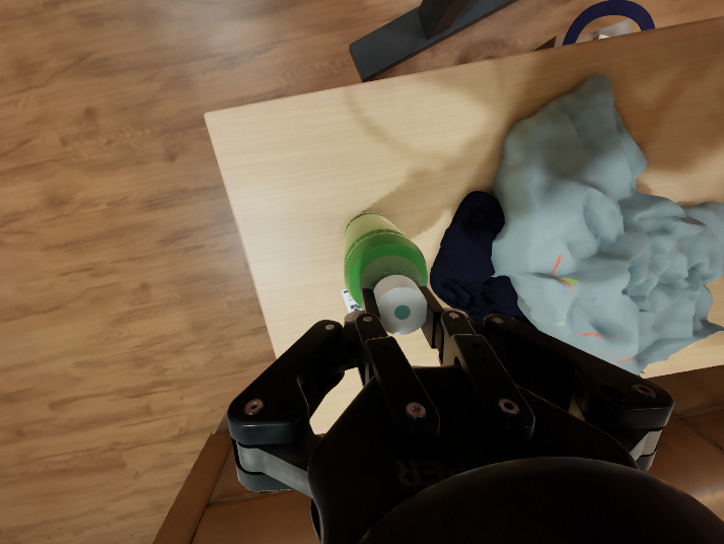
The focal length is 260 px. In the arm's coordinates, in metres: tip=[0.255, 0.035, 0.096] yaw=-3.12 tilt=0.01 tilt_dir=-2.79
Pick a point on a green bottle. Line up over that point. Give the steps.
Green bottle: pixel (388, 253)
Spot straight below the gripper: (367, 240)
Offset right in the image: about 0.000 m
Offset up in the image: about 0.029 m (as if seen from straight overhead; perspective puts the point's pixel below the landing spot)
Image right, in the arm's axes = (cos(yaw), sin(yaw)) = (cos(-3.12), sin(-3.12)) = (-1.000, -0.022)
Image up, in the arm's axes = (-sin(yaw), cos(yaw)) = (0.022, -1.000)
Move = offset right * image right + offset up * image up = 0.000 * (-1.000, -0.022) + 0.029 * (0.022, -1.000) = (0.001, -0.029) m
Target = tip + move = (0.255, 0.035) + (0.001, -0.029) = (0.256, 0.006) m
Distance to move = sqrt(0.001^2 + (-0.029)^2) = 0.029 m
Lined up before moving (within 0.02 m)? 0.029 >= 0.02, so no
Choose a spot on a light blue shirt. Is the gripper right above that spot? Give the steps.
Light blue shirt: pixel (608, 285)
Spot straight below the gripper: (367, 240)
Offset right in the image: about 0.222 m
Offset up in the image: about -0.026 m
Image right, in the arm's axes = (cos(yaw), sin(yaw)) = (cos(-3.12), sin(-3.12)) = (-1.000, -0.022)
Image up, in the arm's axes = (-sin(yaw), cos(yaw)) = (0.022, -1.000)
Move = offset right * image right + offset up * image up = 0.222 * (-1.000, -0.022) + (-0.026) * (0.022, -1.000) = (-0.223, 0.021) m
Target = tip + move = (0.255, 0.035) + (-0.223, 0.021) = (0.032, 0.056) m
Distance to move = sqrt((-0.223)^2 + 0.021^2) = 0.224 m
Lined up (within 0.02 m)? 0.224 >= 0.02, so no
